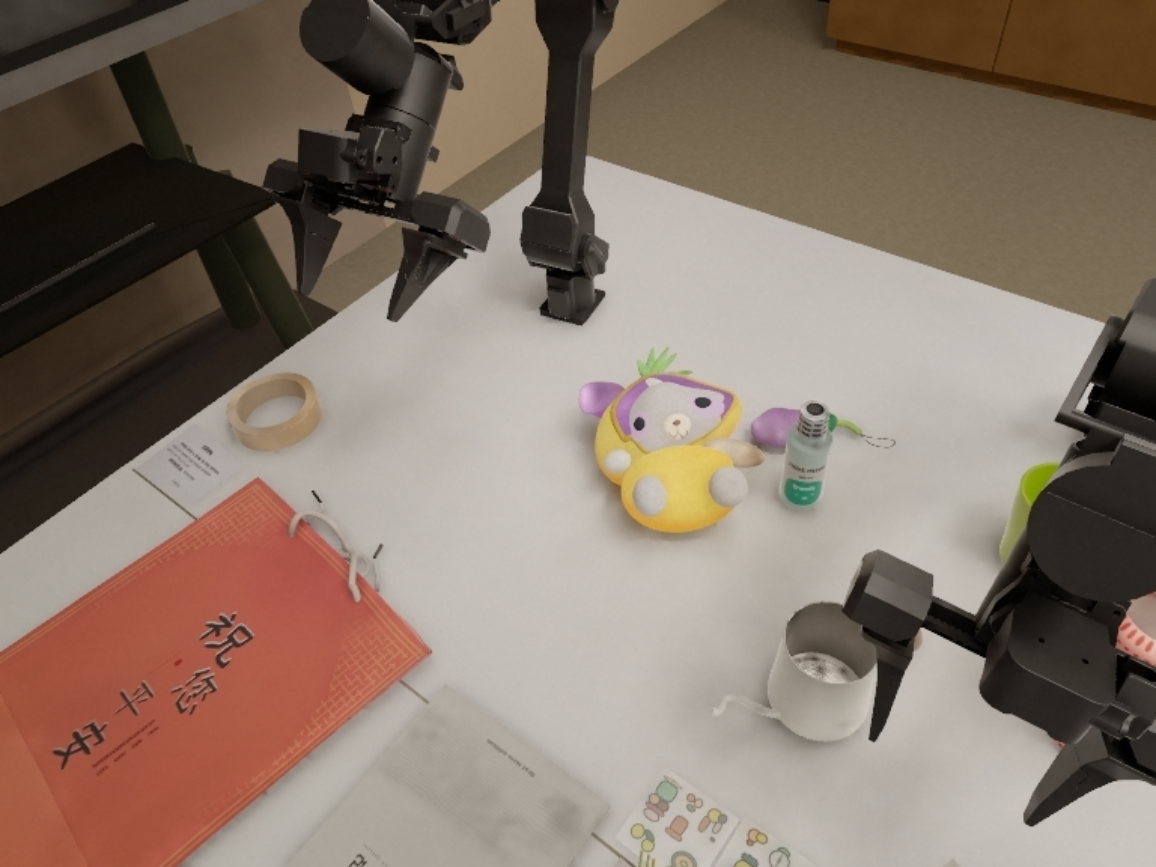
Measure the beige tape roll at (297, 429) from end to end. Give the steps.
Physical size ≈ 9.6 cm
Edges: (233, 429), (317, 395)
Size in pixels = √((317 - 233)² + (429 - 395)²) = 91 px
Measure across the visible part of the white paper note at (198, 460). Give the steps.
Physical size ≈ 7.6 cm
Edges: (162, 488), (219, 444)
Size in pixels = √((219 - 162)² + (488 - 444)²) = 72 px
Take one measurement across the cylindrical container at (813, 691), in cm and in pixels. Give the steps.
Physical size ≈ 8.6 cm
Edges: (775, 658), (857, 729)
Size in pixels = √((857 - 775)² + (729 - 658)²) = 108 px
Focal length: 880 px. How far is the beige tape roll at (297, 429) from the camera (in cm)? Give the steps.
Distance = focal length · physical size / size in pixels = 880 · 9.6 / 91 = 92.8 cm
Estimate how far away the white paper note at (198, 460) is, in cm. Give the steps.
Distance = focal length · physical size / size in pixels = 880 · 7.6 / 72 = 92.9 cm
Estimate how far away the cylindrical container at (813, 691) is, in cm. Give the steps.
Distance = focal length · physical size / size in pixels = 880 · 8.6 / 108 = 70.1 cm
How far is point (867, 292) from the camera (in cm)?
108.7
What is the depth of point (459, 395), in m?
1.017
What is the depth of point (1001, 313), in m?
1.041
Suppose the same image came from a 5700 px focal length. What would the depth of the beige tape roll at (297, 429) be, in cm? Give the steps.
Distance = focal length · physical size / size in pixels = 5700 · 9.6 / 91 = 601.3 cm
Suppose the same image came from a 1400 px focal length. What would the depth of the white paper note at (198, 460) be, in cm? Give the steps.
Distance = focal length · physical size / size in pixels = 1400 · 7.6 / 72 = 147.8 cm
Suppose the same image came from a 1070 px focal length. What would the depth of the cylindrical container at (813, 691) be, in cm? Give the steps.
Distance = focal length · physical size / size in pixels = 1070 · 8.6 / 108 = 85.2 cm
